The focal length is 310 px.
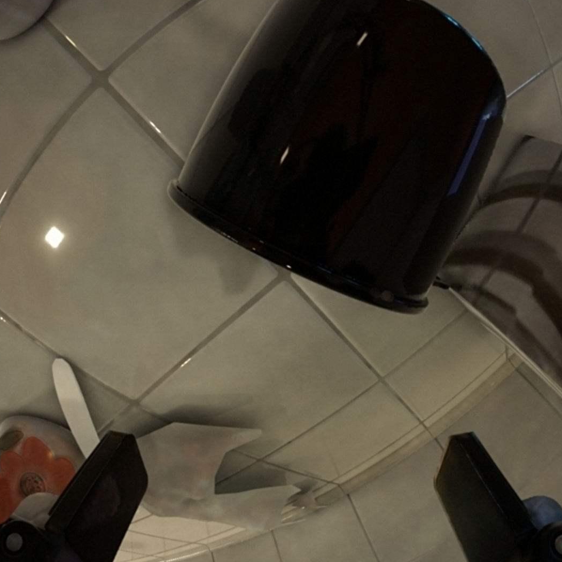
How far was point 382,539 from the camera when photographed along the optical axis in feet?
0.702

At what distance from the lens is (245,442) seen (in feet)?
0.551

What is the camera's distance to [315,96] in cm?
4.4

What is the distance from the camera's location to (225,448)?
16.6 centimetres

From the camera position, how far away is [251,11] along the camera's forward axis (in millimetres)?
80

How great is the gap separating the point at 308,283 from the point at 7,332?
15.5 centimetres

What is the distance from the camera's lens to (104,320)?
12.4 centimetres

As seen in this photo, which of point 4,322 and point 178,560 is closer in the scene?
point 4,322

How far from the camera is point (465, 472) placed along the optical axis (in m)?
0.055

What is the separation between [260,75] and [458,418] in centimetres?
32.8

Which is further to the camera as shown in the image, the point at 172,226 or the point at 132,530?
the point at 132,530

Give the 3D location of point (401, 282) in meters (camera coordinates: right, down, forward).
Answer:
(0.023, 0.000, 0.055)

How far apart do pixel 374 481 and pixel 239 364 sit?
23.3cm

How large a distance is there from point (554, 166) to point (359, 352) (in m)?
0.156

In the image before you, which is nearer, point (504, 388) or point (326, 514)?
point (504, 388)

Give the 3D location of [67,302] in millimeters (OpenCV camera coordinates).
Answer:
(-95, 8, 114)

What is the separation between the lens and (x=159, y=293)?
0.410 feet
